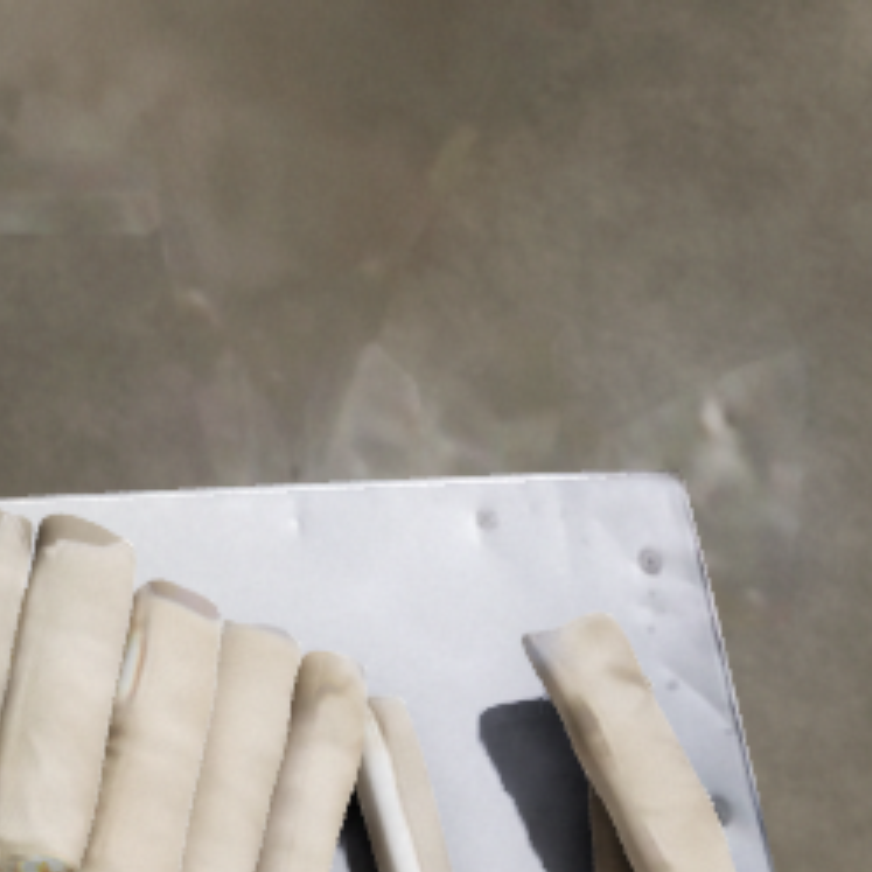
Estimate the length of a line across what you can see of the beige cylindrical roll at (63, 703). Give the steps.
Actual size ≈ 3.0 cm
Edges: (4, 692), (111, 712)
Size in pixels = √((111 - 4)² + (712 - 692)²) = 109 px
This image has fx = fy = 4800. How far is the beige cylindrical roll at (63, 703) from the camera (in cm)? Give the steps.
Distance = focal length · actual size / size in pixels = 4800 · 3.0 / 109 = 132.1 cm
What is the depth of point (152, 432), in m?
2.141
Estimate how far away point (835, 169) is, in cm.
231.6
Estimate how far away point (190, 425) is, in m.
2.149
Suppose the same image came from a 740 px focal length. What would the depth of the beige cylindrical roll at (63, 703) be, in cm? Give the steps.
Distance = focal length · actual size / size in pixels = 740 · 3.0 / 109 = 20.4 cm
